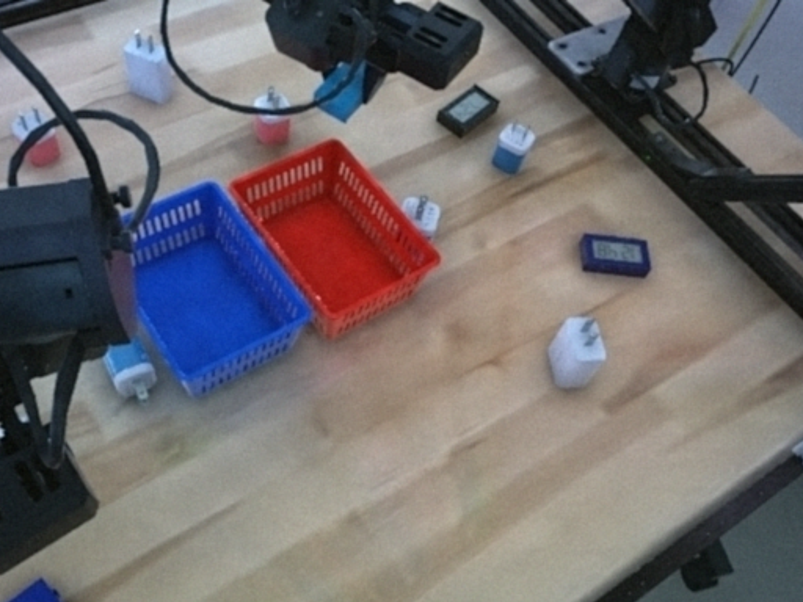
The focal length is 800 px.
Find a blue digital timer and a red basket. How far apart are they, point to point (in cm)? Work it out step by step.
Blue digital timer: at (607, 251), depth: about 70.7 cm
Red basket: at (334, 248), depth: about 68.9 cm
Gap in the image plane: about 24.0 cm
Depth gap = 70.7 - 68.9 = 1.8 cm
Distance = sqrt(gap in the image plane^2 + depth gap^2) = sqrt(24.0^2 + 1.8^2) = 24.1 cm
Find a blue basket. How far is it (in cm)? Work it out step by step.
Pixel: (182, 319)
Edge pixels: (144, 327), (264, 247)
Span in the image = sqrt((264 - 144)^2 + (327 - 247)^2) = 144 px
Physical span: about 11.1 cm
Depth = focal length * physical span / span in the image = 800 * 11.1 / 144 = 61.7 cm
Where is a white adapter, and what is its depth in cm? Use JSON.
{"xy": [574, 370], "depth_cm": 62.0}
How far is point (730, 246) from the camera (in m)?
0.74
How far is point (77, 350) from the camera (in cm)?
32.3
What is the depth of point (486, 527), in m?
0.58
